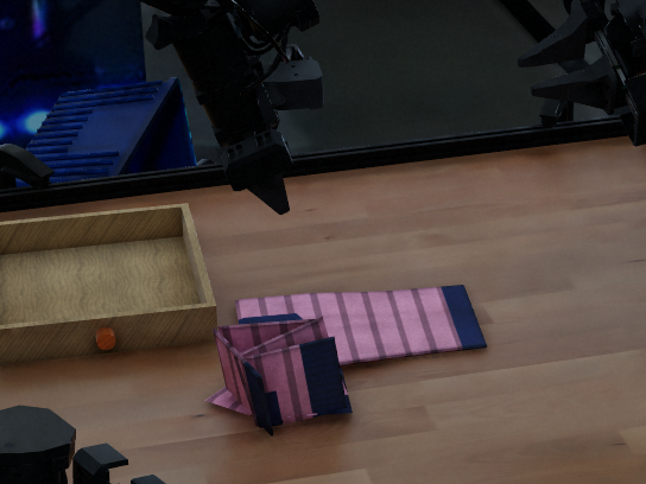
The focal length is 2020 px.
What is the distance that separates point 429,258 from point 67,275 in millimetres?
375

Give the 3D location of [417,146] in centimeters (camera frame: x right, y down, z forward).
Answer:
(10.8, -10.9, 231.1)

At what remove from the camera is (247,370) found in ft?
5.811

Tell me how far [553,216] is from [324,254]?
25.9 centimetres

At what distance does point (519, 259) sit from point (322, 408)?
0.370m

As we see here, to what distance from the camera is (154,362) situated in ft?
6.323

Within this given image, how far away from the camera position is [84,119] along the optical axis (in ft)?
10.895

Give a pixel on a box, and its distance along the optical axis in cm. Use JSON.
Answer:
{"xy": [146, 265], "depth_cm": 209.8}

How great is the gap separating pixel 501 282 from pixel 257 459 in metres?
0.398

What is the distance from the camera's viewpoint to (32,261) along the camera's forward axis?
2113mm

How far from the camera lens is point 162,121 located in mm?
3499

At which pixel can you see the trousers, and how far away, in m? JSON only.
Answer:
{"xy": [268, 350], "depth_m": 1.789}

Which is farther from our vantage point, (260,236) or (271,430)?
(260,236)

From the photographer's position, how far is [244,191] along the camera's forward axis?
226.2cm

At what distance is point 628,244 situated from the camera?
2.119 metres

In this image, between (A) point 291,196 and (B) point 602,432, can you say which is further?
(A) point 291,196

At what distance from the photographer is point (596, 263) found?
208.3 cm

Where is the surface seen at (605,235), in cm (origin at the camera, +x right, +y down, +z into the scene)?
(29.8, -0.7, 214.1)

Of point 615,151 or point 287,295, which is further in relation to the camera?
point 615,151
